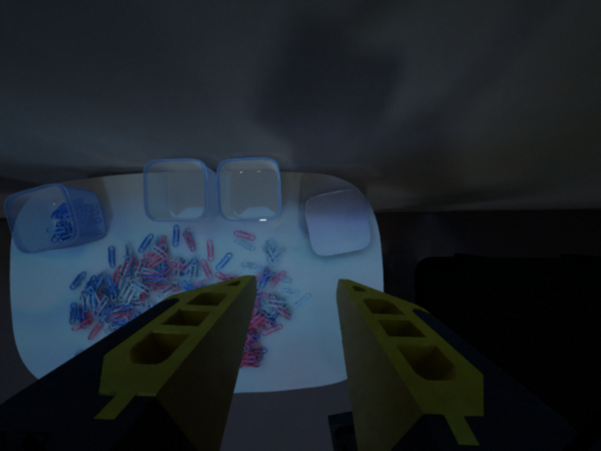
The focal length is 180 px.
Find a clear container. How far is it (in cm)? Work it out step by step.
Pixel: (32, 237)
Edge pixels: (46, 184), (62, 248)
Size in pixels = √((62 − 46)² + (248 − 184)²) = 66 px
True size ≈ 7.8 cm
Depth = focal length × true size / size in pixels = 180 × 7.8 / 66 = 21.3 cm
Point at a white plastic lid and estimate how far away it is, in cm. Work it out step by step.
Pixel: (336, 219)
Edge pixels: (332, 192), (343, 252)
Size in pixels = √((343 − 332)² + (252 − 192)²) = 61 px
True size ≈ 8.0 cm
Depth = focal length × true size / size in pixels = 180 × 8.0 / 61 = 23.6 cm
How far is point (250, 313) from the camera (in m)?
0.09
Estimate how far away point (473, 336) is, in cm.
43.1
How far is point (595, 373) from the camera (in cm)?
41.7
